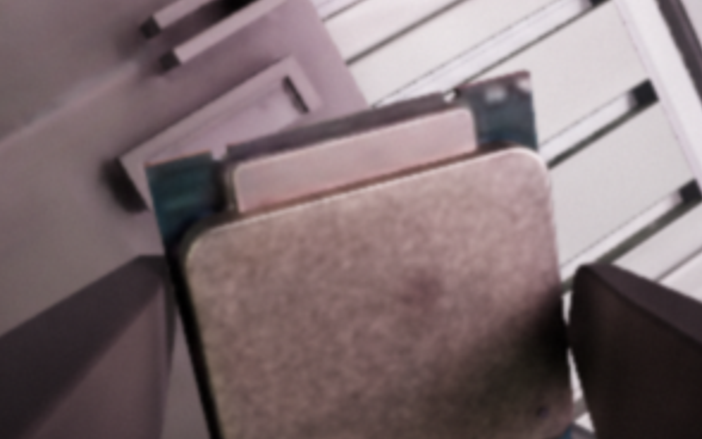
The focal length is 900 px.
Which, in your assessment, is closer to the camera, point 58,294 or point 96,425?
point 96,425

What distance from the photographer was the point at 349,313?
0.332 ft

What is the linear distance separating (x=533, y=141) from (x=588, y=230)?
0.22 meters

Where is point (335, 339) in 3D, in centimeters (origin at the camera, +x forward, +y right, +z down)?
(10.2, -0.2, 1.3)

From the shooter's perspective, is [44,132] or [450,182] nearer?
[450,182]

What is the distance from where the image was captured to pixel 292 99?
0.26 m

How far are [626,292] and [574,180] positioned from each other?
22.3 cm

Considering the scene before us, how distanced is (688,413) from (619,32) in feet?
0.83

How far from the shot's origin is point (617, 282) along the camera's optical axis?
101mm

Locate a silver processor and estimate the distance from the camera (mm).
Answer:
(368, 363), 104 mm

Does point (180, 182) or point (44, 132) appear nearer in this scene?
point (180, 182)

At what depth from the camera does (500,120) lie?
0.10m

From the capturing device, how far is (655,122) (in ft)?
1.07

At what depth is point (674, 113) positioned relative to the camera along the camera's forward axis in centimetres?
32.8

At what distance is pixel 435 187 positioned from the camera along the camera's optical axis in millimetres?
100

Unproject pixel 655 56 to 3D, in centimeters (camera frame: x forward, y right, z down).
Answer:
(32.4, 10.6, -5.7)

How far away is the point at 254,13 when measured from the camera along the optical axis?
0.24 meters

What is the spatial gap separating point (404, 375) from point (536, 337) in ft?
0.05
